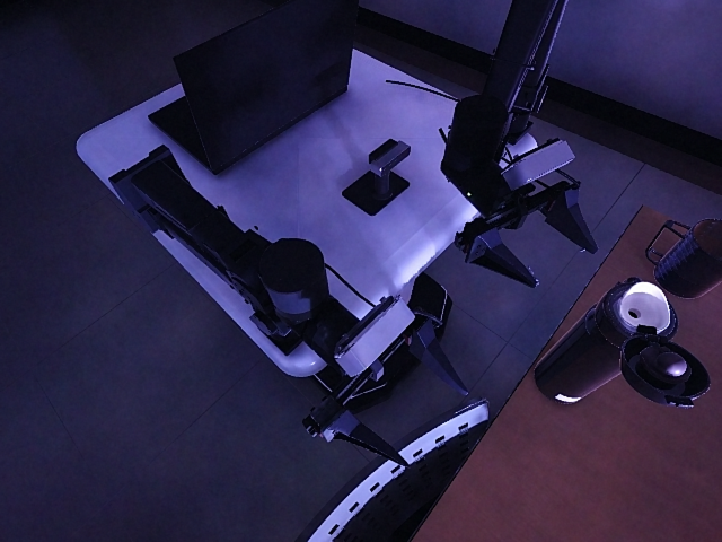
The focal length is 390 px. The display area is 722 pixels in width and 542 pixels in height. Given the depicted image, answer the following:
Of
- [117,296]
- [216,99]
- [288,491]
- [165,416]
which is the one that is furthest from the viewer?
[117,296]

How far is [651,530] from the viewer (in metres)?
0.43

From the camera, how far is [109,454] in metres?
1.22

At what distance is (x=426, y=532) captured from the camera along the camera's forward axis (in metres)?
0.44

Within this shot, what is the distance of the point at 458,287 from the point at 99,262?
4.872ft

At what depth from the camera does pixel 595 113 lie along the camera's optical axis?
6.368ft

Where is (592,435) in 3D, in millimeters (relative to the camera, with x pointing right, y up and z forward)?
(293, -207, 489)

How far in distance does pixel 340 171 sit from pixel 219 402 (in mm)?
921

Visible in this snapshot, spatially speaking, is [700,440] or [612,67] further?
[612,67]

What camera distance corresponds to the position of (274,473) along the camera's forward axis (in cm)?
116.0

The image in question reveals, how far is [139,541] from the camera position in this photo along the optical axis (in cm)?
108.7

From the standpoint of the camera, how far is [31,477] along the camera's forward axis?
1.19 meters

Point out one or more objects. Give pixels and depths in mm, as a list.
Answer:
- laptop [230,68]: 617 mm
- dark cup [698,247]: 516 mm
- black bottle lid [671,374]: 298 mm
- dark insulated bottle [572,370]: 436 mm

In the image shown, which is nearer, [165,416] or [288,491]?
[288,491]

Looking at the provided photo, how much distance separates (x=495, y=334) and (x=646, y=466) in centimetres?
90.0

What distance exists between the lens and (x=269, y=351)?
59.2cm

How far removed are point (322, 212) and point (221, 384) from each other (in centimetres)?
87.4

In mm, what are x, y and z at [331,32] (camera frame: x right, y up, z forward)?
(-56, 450, 730)
